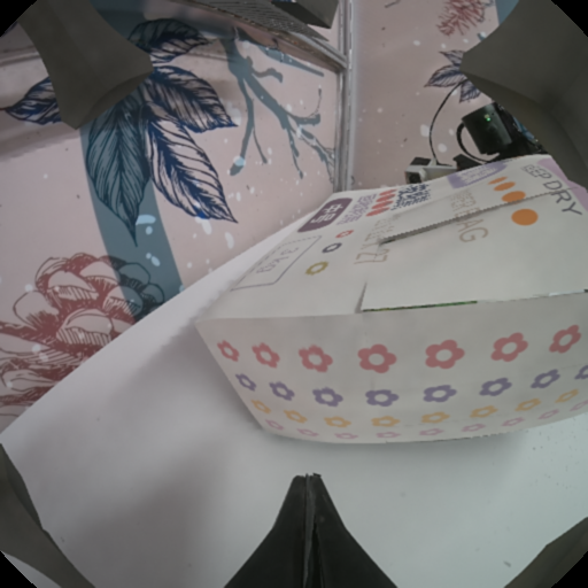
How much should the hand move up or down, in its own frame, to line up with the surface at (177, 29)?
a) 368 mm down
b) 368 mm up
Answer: b)
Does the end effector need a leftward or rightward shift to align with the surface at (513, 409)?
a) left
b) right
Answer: b)
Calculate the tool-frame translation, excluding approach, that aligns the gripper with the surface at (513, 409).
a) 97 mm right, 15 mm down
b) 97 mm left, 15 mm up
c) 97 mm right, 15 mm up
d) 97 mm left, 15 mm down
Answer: c)
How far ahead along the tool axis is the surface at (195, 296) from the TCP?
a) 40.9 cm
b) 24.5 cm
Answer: b)
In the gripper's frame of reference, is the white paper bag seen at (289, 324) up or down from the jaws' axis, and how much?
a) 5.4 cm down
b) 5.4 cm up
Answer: b)
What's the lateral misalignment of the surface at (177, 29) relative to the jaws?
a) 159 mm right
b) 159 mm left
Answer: b)
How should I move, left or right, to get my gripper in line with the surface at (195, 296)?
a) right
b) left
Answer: b)
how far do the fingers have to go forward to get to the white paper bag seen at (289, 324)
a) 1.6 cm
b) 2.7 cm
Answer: b)
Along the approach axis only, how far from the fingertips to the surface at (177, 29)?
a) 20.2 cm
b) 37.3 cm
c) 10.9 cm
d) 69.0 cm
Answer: a)
